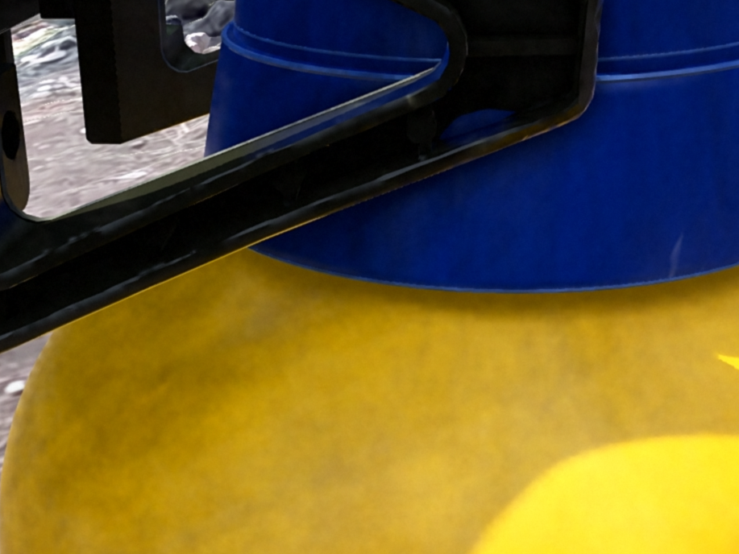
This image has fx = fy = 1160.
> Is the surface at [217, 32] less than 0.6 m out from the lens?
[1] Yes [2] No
2
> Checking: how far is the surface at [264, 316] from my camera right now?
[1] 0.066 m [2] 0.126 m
2
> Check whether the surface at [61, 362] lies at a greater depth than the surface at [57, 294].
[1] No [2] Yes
2
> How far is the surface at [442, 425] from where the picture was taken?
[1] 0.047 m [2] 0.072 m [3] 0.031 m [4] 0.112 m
4
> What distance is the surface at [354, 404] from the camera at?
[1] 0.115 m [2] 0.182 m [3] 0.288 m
1
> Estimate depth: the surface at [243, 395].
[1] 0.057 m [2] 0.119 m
2
